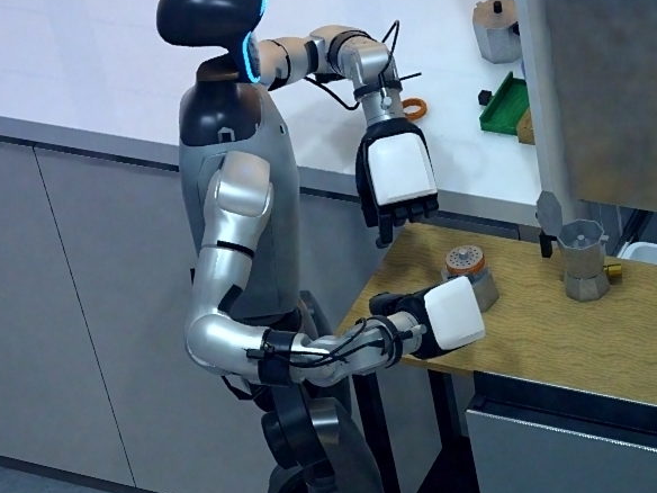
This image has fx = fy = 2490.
I'd like the distance from the camera to the large filter at (458,257).
Answer:
approximately 3.32 m
In this photo, does the small jug at (573,244) lie less than 8 m from the point the shot was taken from? (yes/no)
Answer:
yes
please estimate depth for the small boiler at (584,288)
Answer:
approximately 3.30 m
In this picture, how far from the camera is the spot at pixel (86,244)?
Answer:
approximately 3.89 m
Please determine how far apart the small jug at (573,244) and the large filter at (458,257) are.
Answer:
approximately 0.15 m
Can you estimate how far the spot at pixel (146,211) is from the small boiler at (584,288)?
Answer:
approximately 0.78 m
